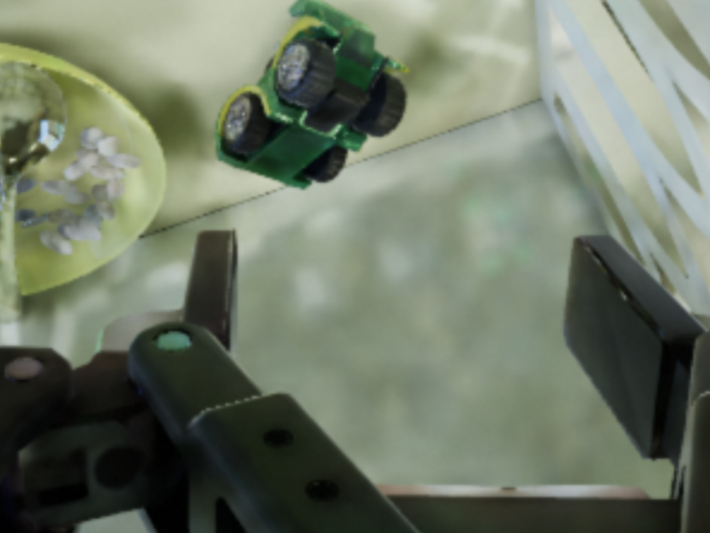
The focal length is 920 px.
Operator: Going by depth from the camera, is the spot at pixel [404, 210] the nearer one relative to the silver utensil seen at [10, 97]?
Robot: No
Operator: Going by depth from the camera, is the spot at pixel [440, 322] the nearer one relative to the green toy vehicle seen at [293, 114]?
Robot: No
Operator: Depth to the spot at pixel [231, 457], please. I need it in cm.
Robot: Close to 9.2 cm.
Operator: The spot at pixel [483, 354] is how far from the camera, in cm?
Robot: Approximately 43.3 cm.
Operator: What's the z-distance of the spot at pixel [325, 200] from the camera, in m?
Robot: Depth: 0.483 m.
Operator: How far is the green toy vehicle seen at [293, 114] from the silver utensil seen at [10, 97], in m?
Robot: Somewhere around 0.119 m.
